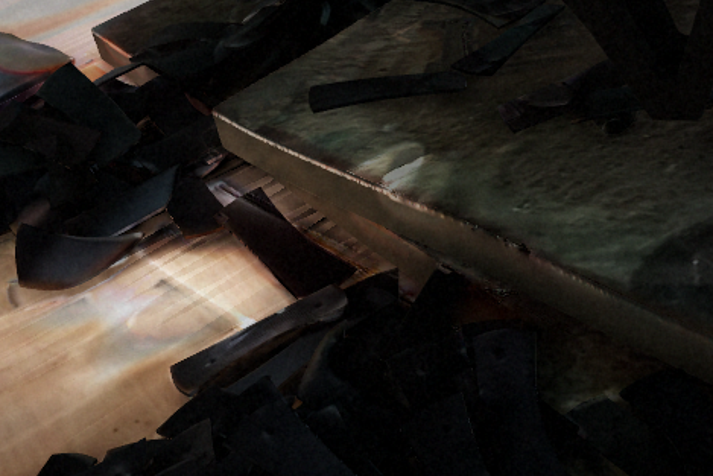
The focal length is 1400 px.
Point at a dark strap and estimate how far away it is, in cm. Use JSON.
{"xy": [455, 475], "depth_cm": 34.6}
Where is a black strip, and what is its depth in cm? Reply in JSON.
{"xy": [183, 64], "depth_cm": 55.9}
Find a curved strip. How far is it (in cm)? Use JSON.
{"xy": [605, 105], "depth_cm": 40.1}
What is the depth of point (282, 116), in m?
0.497
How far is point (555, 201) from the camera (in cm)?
41.6
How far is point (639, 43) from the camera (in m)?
0.379
